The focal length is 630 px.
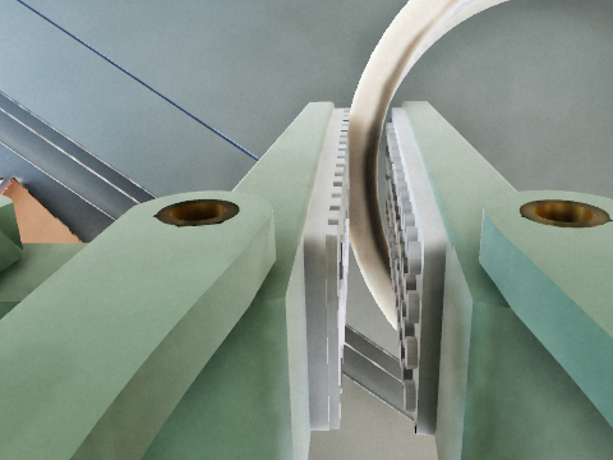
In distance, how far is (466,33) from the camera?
0.538 feet

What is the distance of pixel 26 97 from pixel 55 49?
1.5 centimetres

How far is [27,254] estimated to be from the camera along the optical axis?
0.171 feet

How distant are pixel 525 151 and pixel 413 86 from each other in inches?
1.32

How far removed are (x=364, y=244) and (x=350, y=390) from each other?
4.51 inches

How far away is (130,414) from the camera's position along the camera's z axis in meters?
0.027

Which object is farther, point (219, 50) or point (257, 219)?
point (219, 50)

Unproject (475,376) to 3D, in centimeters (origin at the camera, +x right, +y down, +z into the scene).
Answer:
(1.2, 1.0, 4.4)

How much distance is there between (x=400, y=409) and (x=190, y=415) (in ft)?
0.511

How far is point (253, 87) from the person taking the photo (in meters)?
0.169

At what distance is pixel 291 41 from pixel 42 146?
3.46 inches

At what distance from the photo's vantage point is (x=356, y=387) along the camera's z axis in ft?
0.705

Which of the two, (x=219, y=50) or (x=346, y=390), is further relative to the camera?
(x=346, y=390)

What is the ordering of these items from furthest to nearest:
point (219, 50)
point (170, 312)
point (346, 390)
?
point (346, 390) > point (219, 50) > point (170, 312)

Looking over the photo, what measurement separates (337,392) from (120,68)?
135mm

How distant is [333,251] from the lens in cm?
5.8

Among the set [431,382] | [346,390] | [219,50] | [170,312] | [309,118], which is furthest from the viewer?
[346,390]

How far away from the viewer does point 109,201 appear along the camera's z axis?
0.199 meters

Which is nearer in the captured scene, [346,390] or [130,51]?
[130,51]

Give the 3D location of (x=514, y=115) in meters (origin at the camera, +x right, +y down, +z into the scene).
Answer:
(0.053, -0.029, 0.163)

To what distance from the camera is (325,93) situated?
0.167m

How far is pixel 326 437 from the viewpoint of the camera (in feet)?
0.709

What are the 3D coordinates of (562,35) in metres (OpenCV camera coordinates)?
(0.065, -0.050, 0.162)
